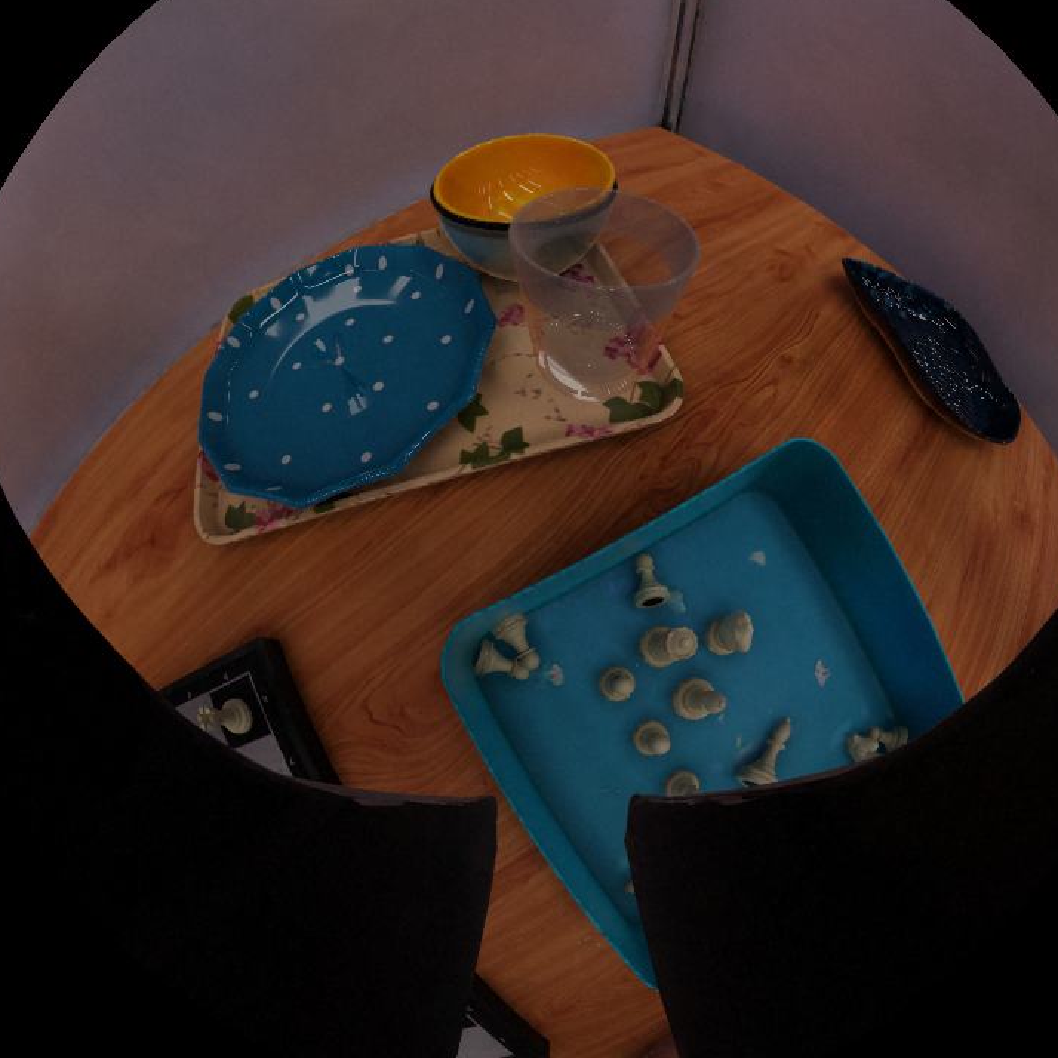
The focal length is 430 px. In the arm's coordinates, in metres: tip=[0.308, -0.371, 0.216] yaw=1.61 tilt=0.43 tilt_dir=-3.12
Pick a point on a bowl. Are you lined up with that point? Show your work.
Bowl: at (467, 236)
Spot straight below the gripper: (553, 716)
Offset right in the image ≈ -0.048 m
Offset up in the image ≈ 0.238 m
Image right, in the arm's axes = (cos(yaw), sin(yaw)) = (cos(1.61), sin(1.61)) = (-0.039, 0.999)
Image up, in the arm's axes = (-sin(yaw), cos(yaw)) = (-0.999, -0.039)
Move = offset right × image right + offset up × image up = -0.048 × (-0.039, 0.999) + 0.238 × (-0.999, -0.039) = (-0.236, -0.057) m
New position = tip + move = (0.308, -0.371) + (-0.236, -0.057) = (0.072, -0.428) m
Distance to move = √((-0.236)² + (-0.057)²) = 0.243 m
Lined up (within 0.02 m)? 0.243 ≥ 0.02, so no
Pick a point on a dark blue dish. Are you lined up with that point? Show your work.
Dark blue dish: at (950, 375)
Spot straight below the gripper: (553, 716)
Offset right in the image ≈ 0.353 m
Offset up in the image ≈ 0.217 m
Image right, in the arm's axes = (cos(yaw), sin(yaw)) = (cos(1.61), sin(1.61)) = (-0.039, 0.999)
Image up, in the arm's axes = (-sin(yaw), cos(yaw)) = (-0.999, -0.039)
Move = offset right × image right + offset up × image up = 0.353 × (-0.039, 0.999) + 0.217 × (-0.999, -0.039) = (-0.231, 0.344) m
New position = tip + move = (0.308, -0.371) + (-0.231, 0.344) = (0.077, -0.027) m
Distance to move = √((-0.231)² + 0.344²) = 0.414 m
Lined up (within 0.02 m)? 0.414 ≥ 0.02, so no
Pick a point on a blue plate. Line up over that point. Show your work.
Blue plate: at (289, 380)
Spot straight below the gripper: (553, 716)
Offset right in the image ≈ -0.167 m
Offset up in the image ≈ 0.181 m
Image right, in the arm's axes = (cos(yaw), sin(yaw)) = (cos(1.61), sin(1.61)) = (-0.039, 0.999)
Image up, in the arm's axes = (-sin(yaw), cos(yaw)) = (-0.999, -0.039)
Move = offset right × image right + offset up × image up = -0.167 × (-0.039, 0.999) + 0.181 × (-0.999, -0.039) = (-0.174, -0.174) m
New position = tip + move = (0.308, -0.371) + (-0.174, -0.174) = (0.134, -0.545) m
Distance to move = √((-0.174)² + (-0.174)²) = 0.246 m
Lined up already (within 0.02 m)? 0.246 ≥ 0.02, so no
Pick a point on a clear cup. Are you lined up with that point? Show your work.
Clear cup: at (593, 317)
Spot straight below the gripper: (553, 716)
Offset right in the image ≈ 0.016 m
Offset up in the image ≈ 0.152 m
Image right, in the arm's axes = (cos(yaw), sin(yaw)) = (cos(1.61), sin(1.61)) = (-0.039, 0.999)
Image up, in the arm's axes = (-sin(yaw), cos(yaw)) = (-0.999, -0.039)
Move = offset right × image right + offset up × image up = 0.016 × (-0.039, 0.999) + 0.152 × (-0.999, -0.039) = (-0.152, 0.010) m
New position = tip + move = (0.308, -0.371) + (-0.152, 0.010) = (0.156, -0.361) m
Distance to move = √((-0.152)² + 0.010²) = 0.152 m
Lined up (within 0.02 m)? 0.152 ≥ 0.02, so no
